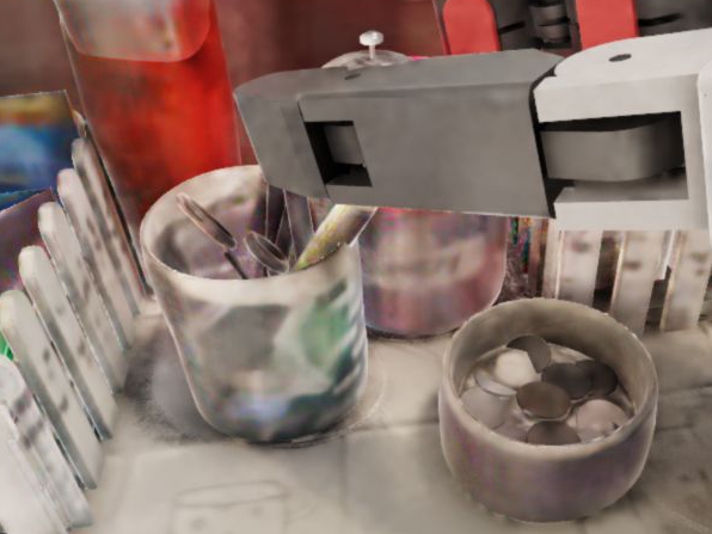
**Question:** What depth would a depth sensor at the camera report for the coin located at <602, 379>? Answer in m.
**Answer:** 0.356 m.

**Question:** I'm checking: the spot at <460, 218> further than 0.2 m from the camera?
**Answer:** Yes.

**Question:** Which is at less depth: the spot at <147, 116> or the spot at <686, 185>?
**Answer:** The spot at <686, 185>.

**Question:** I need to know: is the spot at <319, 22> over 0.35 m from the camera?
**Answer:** Yes.

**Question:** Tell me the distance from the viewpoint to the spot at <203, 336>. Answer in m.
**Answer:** 0.334 m.

